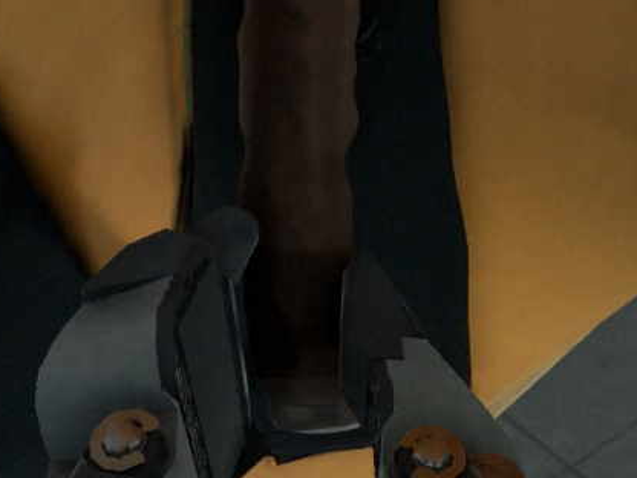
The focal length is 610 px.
What depth does the camera see the dark brown fabric strip at [319, 17] at? 13 cm
What depth does the camera see the spot at [397, 14] at? 17 cm
What depth does the camera see the spot at [0, 366] at? 22 cm
What depth does the camera see the spot at [426, 235] at? 20 cm
